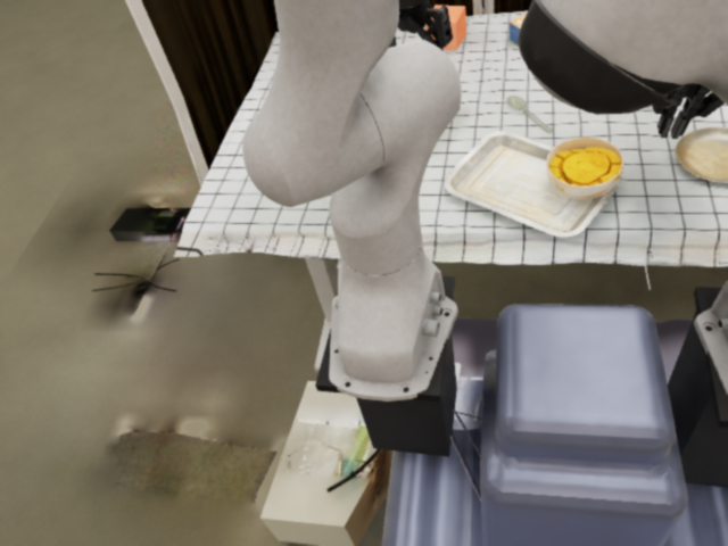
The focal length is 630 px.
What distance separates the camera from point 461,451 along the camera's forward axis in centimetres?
114.9

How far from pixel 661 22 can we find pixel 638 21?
0.044 ft

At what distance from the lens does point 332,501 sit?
4.421 feet

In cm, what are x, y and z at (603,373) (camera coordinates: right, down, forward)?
(29.8, 12.5, 78.1)

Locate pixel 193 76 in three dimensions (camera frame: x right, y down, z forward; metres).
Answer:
(-0.452, -0.522, 1.669)

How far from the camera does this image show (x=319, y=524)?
1324 mm

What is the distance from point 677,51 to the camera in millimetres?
394

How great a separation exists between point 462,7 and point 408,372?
903 mm

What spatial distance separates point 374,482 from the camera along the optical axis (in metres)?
1.391

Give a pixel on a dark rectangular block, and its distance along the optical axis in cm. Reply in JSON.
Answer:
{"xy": [168, 225], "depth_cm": 218.0}

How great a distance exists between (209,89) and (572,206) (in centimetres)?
112.0

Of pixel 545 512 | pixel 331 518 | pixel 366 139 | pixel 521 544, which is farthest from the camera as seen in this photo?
pixel 331 518

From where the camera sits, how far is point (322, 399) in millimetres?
1514

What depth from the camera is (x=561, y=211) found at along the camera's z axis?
1.008m

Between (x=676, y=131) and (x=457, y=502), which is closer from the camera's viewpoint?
(x=676, y=131)

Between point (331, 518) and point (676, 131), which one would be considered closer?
point (676, 131)

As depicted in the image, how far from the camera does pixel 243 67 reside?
69.90 inches

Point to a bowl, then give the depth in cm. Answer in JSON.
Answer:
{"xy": [569, 189], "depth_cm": 97.8}

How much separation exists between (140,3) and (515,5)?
985mm
